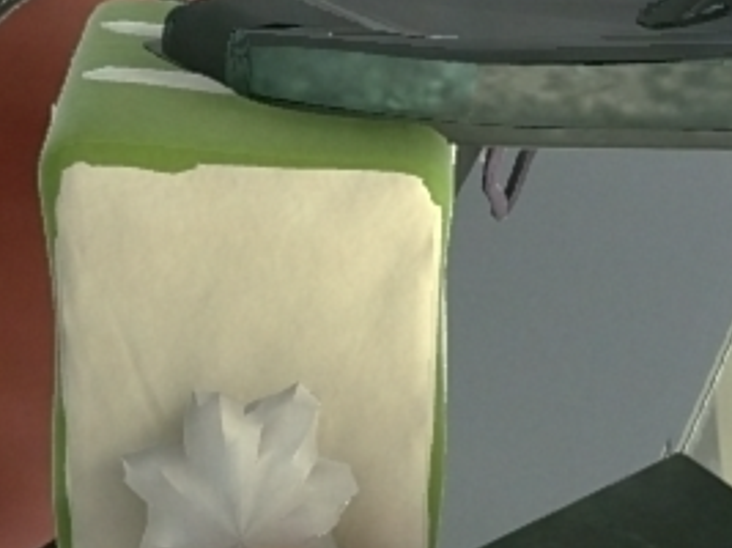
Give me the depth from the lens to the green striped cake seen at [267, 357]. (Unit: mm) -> 133 mm
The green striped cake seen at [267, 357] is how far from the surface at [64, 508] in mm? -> 20 mm
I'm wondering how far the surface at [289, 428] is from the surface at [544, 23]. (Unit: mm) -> 35 mm
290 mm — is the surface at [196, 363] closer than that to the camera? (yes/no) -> yes
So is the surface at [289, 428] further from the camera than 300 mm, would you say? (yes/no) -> no
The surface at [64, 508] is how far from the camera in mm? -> 140 mm
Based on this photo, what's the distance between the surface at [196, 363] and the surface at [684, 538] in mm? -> 90 mm
